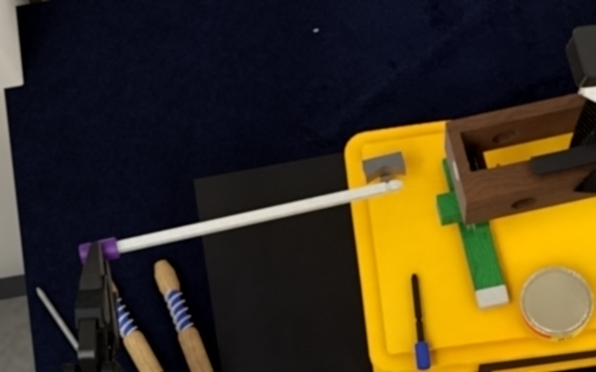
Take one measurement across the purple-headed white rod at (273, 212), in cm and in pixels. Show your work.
True span ~ 30.7 cm
Opposite edges: (101, 250), (402, 184)
Span in pixels = sqrt((402 - 101)**2 + (250 - 184)**2) = 308 px
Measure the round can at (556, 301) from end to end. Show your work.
True span ~ 7.8 cm
Opposite edges: (556, 266), (556, 341)
Span in pixels = 341 - 266 = 75 px
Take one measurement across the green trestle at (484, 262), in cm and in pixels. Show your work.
True span ~ 3.3 cm
Opposite edges: (468, 267), (498, 259)
Span in pixels = sqrt((498 - 468)**2 + (267 - 259)**2) = 31 px
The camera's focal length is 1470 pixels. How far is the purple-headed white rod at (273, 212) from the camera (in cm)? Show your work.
Depth = focal length * true span / span in pixels = 1470 * 30.7 / 308 = 146.5 cm
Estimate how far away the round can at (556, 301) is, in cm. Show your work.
Depth = focal length * true span / span in pixels = 1470 * 7.8 / 75 = 152.9 cm
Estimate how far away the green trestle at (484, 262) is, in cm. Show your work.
Depth = focal length * true span / span in pixels = 1470 * 3.3 / 31 = 156.5 cm
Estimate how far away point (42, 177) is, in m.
1.78
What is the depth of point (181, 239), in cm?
174.0
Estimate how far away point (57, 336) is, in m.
1.71
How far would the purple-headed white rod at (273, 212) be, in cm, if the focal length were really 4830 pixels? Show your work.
Depth = focal length * true span / span in pixels = 4830 * 30.7 / 308 = 481.4 cm
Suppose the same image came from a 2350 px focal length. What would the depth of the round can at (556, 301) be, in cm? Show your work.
Depth = focal length * true span / span in pixels = 2350 * 7.8 / 75 = 244.4 cm
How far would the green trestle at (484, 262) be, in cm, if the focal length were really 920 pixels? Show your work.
Depth = focal length * true span / span in pixels = 920 * 3.3 / 31 = 97.9 cm
